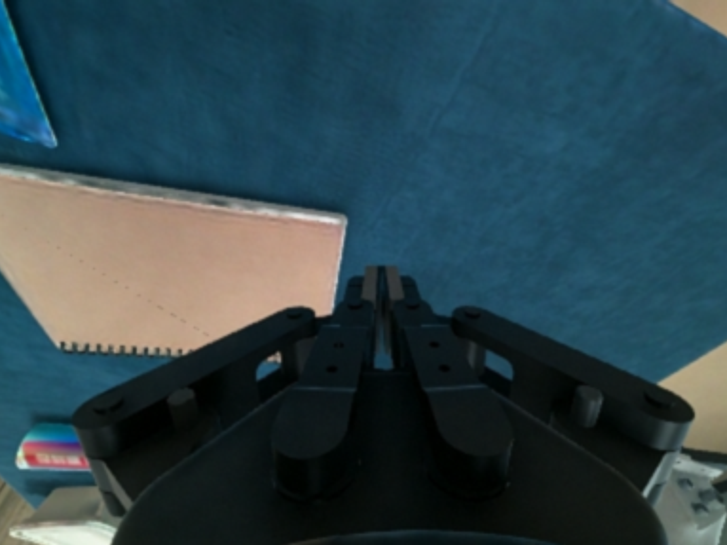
**How far does the TCP still need to travel forward to reach the level of the spiral notebook at (x=160, y=255) (cm)?**
7.5 cm

**Is point (x=712, y=154) at a distance of less than 30 cm from the tips of the gripper fingers? True or false?**
True

**Which way, and how far, should the hand shift sideways to be centered on the spiral notebook at (x=160, y=255) (cm)?**
13.8 cm left

**Sideways move to line up with point (x=232, y=21), please. Measure in cm.**
6.2 cm left

**How far does the TCP still need to travel forward to reach the level of point (x=232, y=21) (cm)?**
4.2 cm

